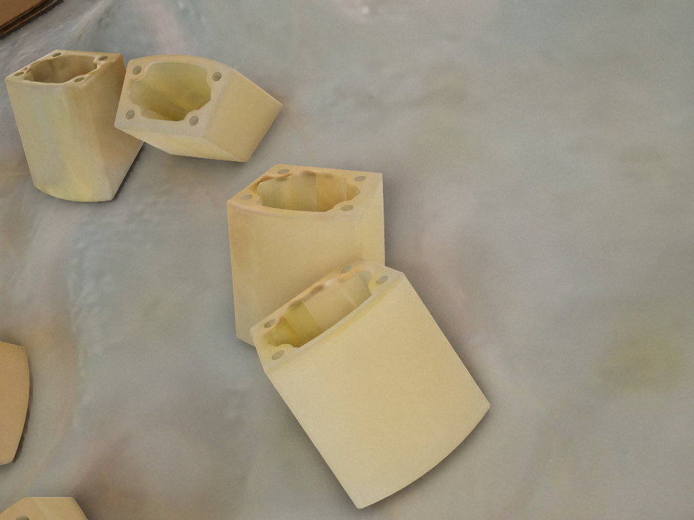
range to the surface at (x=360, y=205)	17.7 cm
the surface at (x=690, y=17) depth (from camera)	21.1 cm
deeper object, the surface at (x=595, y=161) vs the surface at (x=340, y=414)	The surface at (x=595, y=161)
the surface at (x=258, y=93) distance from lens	23.6 cm
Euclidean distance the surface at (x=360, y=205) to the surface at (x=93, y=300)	9.6 cm
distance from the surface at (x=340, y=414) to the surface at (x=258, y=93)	11.8 cm
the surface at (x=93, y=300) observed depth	22.5 cm
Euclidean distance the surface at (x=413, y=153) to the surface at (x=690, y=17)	8.6 cm
